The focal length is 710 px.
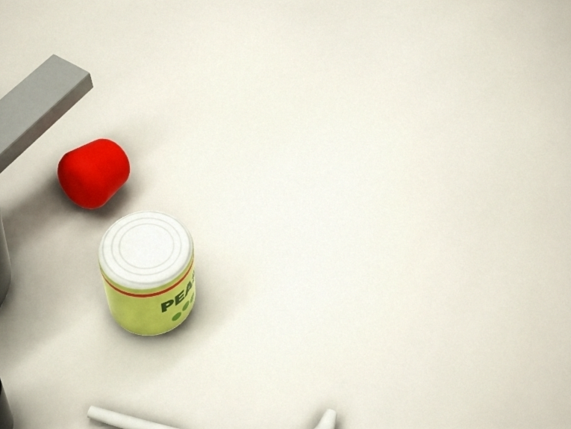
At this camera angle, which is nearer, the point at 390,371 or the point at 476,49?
the point at 390,371

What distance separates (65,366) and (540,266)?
27.1 centimetres

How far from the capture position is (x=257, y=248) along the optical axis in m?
0.404

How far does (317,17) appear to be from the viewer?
0.533m

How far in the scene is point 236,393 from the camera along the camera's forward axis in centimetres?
35.2

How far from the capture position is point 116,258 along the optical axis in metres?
0.331

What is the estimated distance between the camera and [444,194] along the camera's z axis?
1.451 feet

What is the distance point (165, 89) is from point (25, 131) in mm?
130

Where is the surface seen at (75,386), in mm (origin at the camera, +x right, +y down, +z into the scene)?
(-102, 84, 346)

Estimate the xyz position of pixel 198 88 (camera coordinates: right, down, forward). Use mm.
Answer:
(-58, -84, 476)

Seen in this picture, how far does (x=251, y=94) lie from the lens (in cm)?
47.7

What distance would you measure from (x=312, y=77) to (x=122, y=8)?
0.492 ft

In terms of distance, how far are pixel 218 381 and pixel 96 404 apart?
0.195 feet

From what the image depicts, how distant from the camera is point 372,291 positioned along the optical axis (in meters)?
0.395

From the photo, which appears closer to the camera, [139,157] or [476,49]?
[139,157]

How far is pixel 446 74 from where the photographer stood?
510mm

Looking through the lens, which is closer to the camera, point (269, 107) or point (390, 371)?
point (390, 371)
